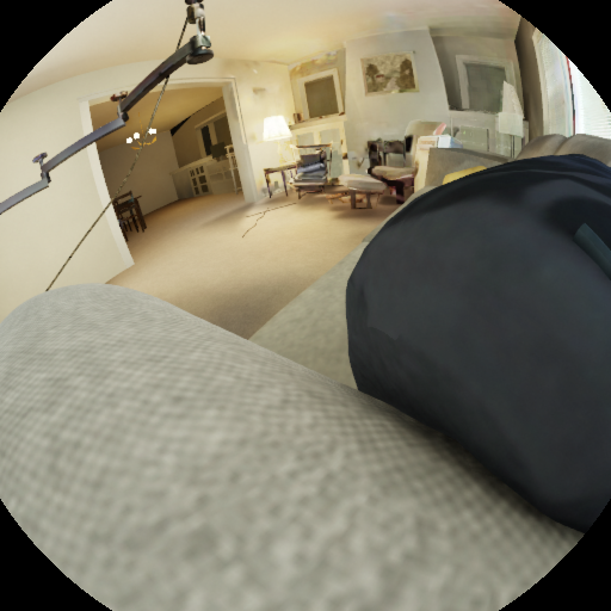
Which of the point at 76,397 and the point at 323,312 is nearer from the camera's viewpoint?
the point at 76,397

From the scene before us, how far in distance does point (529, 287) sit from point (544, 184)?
0.082 feet

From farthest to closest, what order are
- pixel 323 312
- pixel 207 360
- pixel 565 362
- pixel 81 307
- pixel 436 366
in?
pixel 323 312 > pixel 81 307 > pixel 207 360 > pixel 436 366 > pixel 565 362

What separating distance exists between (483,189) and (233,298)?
144.0cm

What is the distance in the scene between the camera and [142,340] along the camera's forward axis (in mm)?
72

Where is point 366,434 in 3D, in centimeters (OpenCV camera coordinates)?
(1.4, 3.0, 5.1)

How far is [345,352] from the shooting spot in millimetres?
357

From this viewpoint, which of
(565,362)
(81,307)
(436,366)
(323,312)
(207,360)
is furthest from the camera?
(323,312)

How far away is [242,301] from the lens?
53.88 inches

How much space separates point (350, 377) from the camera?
0.323 metres

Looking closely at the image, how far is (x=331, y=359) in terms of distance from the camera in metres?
0.353

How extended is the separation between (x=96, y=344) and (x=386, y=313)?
92 millimetres

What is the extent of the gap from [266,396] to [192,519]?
0.123 ft

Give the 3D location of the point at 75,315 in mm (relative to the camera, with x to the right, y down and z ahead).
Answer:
(-108, 5, 82)

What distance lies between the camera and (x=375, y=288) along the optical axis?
0.072 metres

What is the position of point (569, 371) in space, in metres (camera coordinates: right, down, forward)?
(0.036, 0.009, 0.019)

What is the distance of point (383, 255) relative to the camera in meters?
0.066

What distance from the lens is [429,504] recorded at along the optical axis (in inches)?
1.14

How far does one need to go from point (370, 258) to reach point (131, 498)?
0.271 ft

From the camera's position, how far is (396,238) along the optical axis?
0.061 metres

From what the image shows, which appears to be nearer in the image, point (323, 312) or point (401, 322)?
point (401, 322)

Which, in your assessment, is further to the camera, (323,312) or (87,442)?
(323,312)

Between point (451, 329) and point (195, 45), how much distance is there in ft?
1.300
